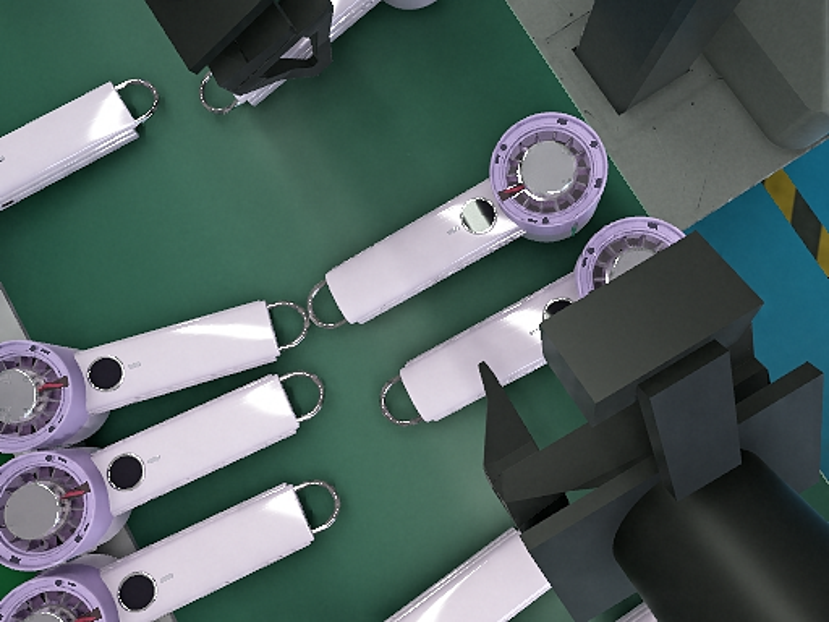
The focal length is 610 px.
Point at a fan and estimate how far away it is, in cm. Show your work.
Pixel: (123, 592)
Edge pixels: (162, 539), (186, 604)
Apparent size = √((186 − 162)² + (604 − 539)²) = 69 px
Physical size ≈ 3.9 cm
Distance from the camera = focal length × physical size ÷ apparent size = 610 × 3.9 ÷ 69 = 34.5 cm
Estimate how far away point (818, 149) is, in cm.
109.8
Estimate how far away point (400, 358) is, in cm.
39.0
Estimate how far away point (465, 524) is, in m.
0.38
